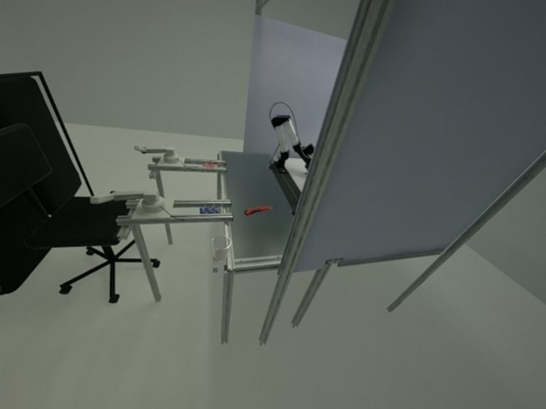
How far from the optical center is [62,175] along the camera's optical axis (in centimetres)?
142.9

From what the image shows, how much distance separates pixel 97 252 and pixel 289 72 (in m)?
1.98

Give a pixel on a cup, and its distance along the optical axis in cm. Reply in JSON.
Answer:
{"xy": [219, 250], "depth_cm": 72.7}

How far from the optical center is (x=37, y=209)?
1061mm

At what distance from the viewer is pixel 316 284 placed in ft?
3.39

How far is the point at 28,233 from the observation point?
1.17 meters

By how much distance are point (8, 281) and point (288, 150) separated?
1844 mm

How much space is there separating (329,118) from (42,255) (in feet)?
6.27

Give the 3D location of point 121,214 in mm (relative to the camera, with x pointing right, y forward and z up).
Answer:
(-947, 1205, -60)

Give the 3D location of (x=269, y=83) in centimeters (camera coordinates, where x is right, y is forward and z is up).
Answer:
(-2.5, 148.3, 93.1)

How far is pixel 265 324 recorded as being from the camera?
1105 millimetres

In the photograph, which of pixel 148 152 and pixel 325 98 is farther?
pixel 325 98

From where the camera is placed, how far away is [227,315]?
39.63 inches

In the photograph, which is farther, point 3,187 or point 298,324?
point 298,324

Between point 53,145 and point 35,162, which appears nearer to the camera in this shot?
point 35,162

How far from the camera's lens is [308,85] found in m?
1.55

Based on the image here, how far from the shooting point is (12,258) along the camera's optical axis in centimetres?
108.3

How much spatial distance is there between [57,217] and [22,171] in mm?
278
